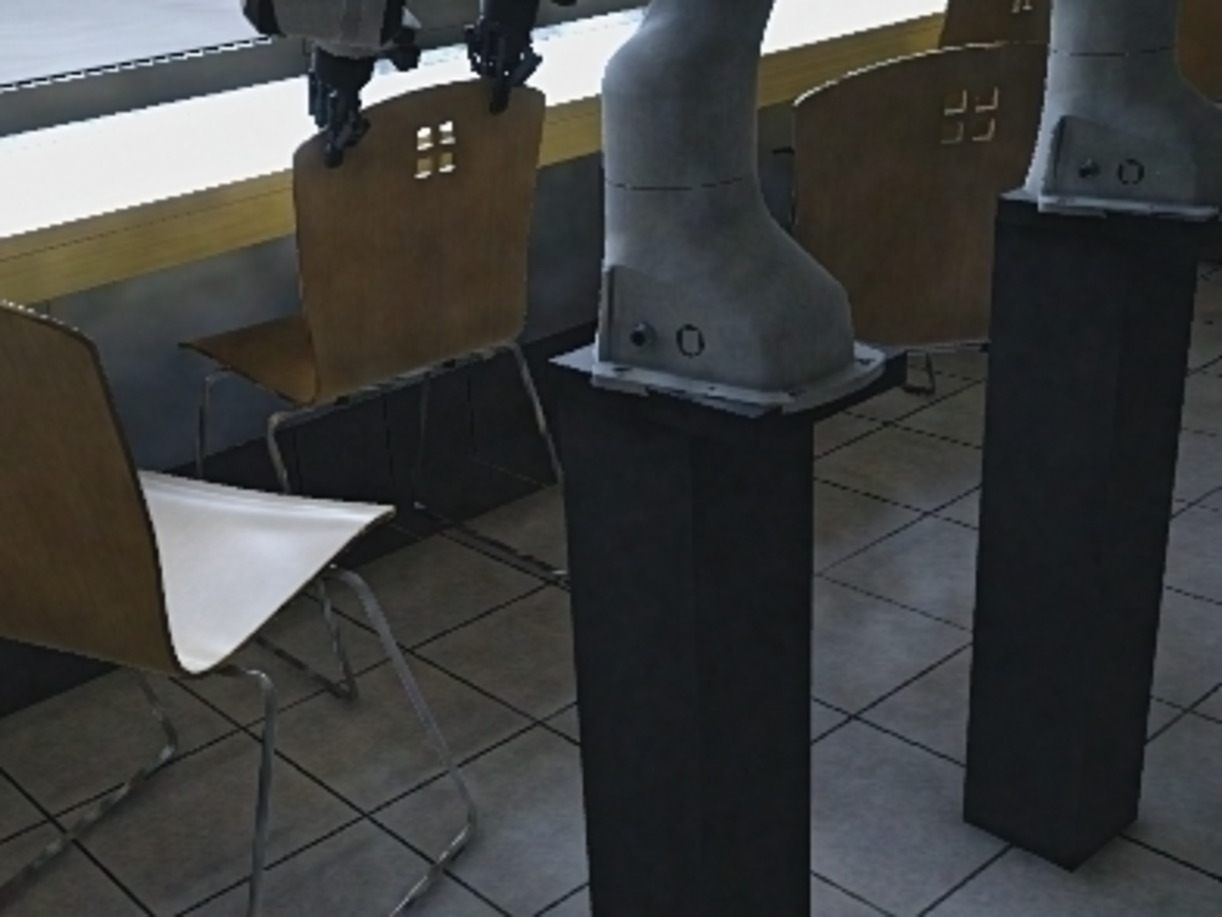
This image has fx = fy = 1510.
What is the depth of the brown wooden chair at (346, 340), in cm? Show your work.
True size ~ 51.4 cm
Endpoints: (184, 349), (520, 331)
Apparent size = sqrt((520 - 184)**2 + (349 - 331)**2) = 336 px
Distance from the camera = focal length * true size / apparent size = 1510 * 51.4 / 336 = 231.0 cm
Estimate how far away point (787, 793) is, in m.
1.30
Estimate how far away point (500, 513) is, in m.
2.76
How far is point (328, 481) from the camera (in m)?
2.82
